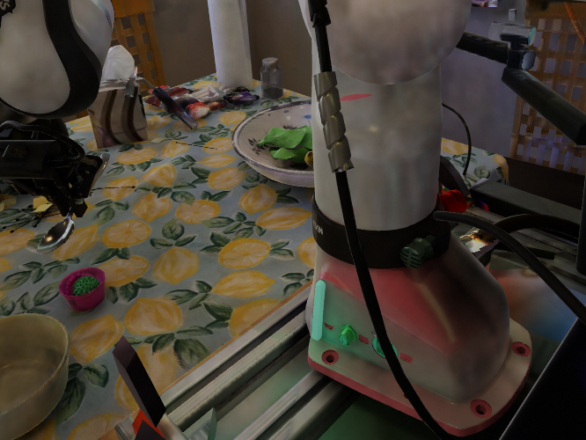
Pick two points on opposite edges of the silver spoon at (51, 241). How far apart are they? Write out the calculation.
Real size ≈ 6.4 cm
Opposite edges: (40, 254), (72, 220)
Size in pixels = sqrt((72 - 40)^2 + (254 - 220)^2) = 47 px
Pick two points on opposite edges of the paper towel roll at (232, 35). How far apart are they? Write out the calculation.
Real size ≈ 9.8 cm
Opposite edges: (212, 38), (248, 34)
Size in pixels = sqrt((248 - 212)^2 + (38 - 34)^2) = 36 px
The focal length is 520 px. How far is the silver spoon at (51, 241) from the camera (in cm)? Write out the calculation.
Depth = focal length * real size / size in pixels = 520 * 6.4 / 47 = 70.8 cm
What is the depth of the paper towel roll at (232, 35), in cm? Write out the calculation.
Depth = focal length * real size / size in pixels = 520 * 9.8 / 36 = 141.6 cm
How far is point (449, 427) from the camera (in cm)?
41.3
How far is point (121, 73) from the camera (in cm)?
114.3
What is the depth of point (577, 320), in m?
0.306
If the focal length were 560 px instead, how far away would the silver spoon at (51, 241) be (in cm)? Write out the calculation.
Depth = focal length * real size / size in pixels = 560 * 6.4 / 47 = 76.3 cm
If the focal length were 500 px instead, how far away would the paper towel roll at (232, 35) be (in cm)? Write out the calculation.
Depth = focal length * real size / size in pixels = 500 * 9.8 / 36 = 136.1 cm
